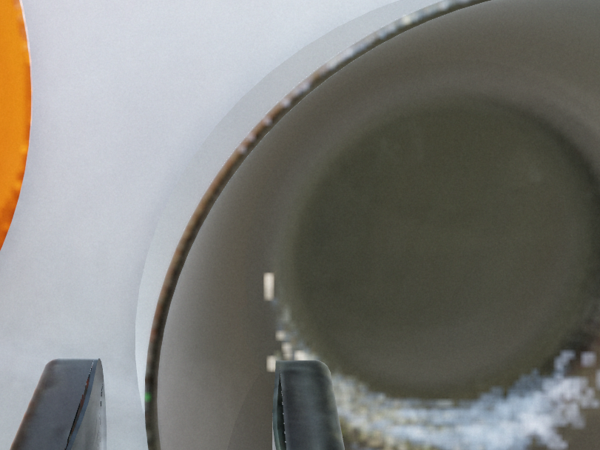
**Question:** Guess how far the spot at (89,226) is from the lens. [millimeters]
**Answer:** 206 mm

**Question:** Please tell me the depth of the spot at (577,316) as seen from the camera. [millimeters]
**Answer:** 223 mm

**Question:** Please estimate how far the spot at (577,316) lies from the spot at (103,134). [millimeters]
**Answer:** 99 mm

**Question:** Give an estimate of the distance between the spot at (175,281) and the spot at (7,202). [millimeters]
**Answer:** 29 mm

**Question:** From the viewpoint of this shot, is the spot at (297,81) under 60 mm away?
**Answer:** No

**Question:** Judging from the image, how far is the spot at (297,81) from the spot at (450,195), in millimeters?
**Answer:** 76 mm

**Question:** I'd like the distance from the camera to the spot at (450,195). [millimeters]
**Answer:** 212 mm

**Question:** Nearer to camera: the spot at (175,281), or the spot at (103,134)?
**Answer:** The spot at (175,281)

